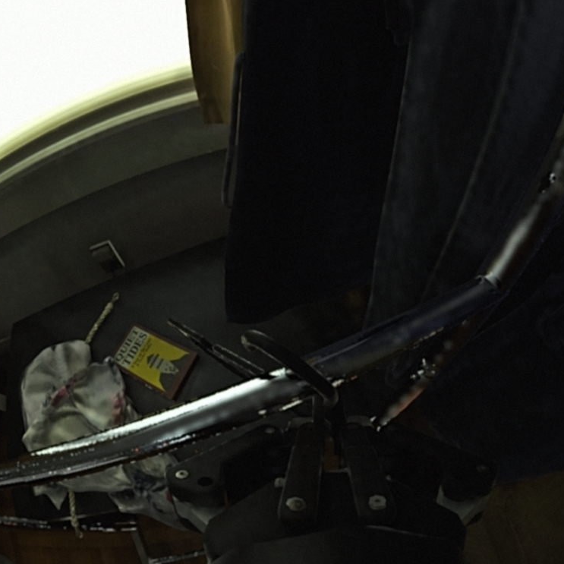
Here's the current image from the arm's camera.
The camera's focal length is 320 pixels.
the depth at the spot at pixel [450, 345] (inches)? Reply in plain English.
The spot at pixel [450, 345] sits about 8.8 in away.
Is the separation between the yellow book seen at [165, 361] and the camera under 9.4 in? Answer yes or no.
No
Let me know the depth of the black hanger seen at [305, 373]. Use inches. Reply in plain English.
Its depth is about 5.0 in.
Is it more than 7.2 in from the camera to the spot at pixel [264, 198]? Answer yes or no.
Yes
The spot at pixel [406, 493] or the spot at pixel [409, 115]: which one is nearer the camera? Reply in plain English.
The spot at pixel [406, 493] is the nearer one.
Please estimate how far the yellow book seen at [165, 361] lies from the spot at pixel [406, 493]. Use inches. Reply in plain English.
The distance is about 22.8 in.
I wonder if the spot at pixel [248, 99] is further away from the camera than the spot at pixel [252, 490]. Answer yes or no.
Yes
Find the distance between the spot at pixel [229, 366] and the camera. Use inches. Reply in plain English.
Its depth is about 14.5 in.
